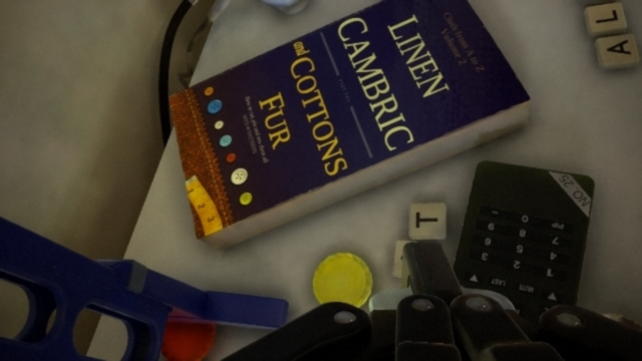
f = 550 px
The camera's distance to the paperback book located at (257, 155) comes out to 314 millimetres.
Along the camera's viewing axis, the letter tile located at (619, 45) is 306 millimetres out.
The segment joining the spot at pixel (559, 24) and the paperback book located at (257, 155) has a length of 195 millimetres.
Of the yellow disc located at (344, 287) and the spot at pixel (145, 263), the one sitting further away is the spot at pixel (145, 263).
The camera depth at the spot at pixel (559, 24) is 329 millimetres.
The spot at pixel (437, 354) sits 100 millimetres from the camera.
